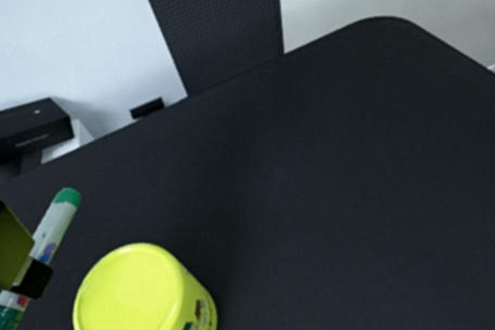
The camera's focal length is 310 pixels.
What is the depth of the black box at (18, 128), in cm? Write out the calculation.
Actual size ≈ 11.9 cm
Edge pixels: (11, 107), (29, 155)
Apparent size = √((29 − 11)² + (155 − 107)²) = 51 px
Distance = focal length × actual size ÷ apparent size = 310 × 11.9 ÷ 51 = 72.3 cm
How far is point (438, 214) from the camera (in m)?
0.299
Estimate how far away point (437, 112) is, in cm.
36.0
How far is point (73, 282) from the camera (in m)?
0.354
